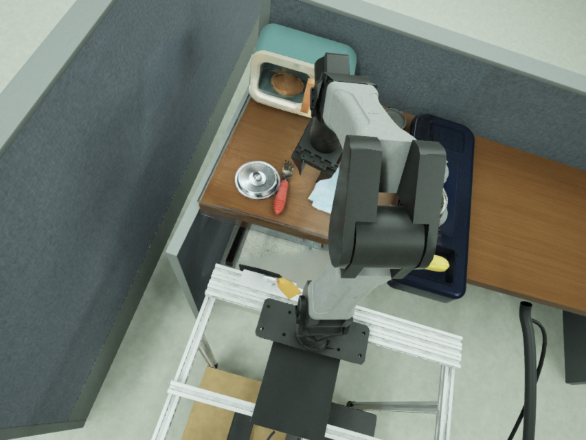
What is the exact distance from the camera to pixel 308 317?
0.577 metres

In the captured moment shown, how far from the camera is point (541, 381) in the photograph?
4.859 feet

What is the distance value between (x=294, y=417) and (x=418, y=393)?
36.03 inches

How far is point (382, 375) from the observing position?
141.6 centimetres

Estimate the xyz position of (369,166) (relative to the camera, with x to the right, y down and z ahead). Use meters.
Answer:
(0.067, -0.047, 0.344)

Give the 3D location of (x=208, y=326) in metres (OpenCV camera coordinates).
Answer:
(-0.296, 0.373, 1.411)

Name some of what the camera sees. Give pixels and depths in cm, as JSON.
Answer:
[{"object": "red handled fork", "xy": [282, 187], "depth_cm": 83.5}, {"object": "silver pot lid", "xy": [253, 174], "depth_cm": 85.4}, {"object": "brown plate", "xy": [285, 80], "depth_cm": 94.2}]

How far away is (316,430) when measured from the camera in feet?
2.162

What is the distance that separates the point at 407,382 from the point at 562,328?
2.395 ft

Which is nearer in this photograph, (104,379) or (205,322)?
(205,322)

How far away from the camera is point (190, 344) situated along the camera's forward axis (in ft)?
2.344

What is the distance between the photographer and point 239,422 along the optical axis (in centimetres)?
111.4

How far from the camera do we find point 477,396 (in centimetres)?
142.9

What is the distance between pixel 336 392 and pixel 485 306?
70.6 cm

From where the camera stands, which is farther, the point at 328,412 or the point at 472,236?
the point at 472,236

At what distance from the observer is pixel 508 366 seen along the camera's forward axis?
1.489 metres

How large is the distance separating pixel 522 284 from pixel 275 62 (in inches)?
27.64

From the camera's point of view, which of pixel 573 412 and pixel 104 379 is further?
pixel 573 412
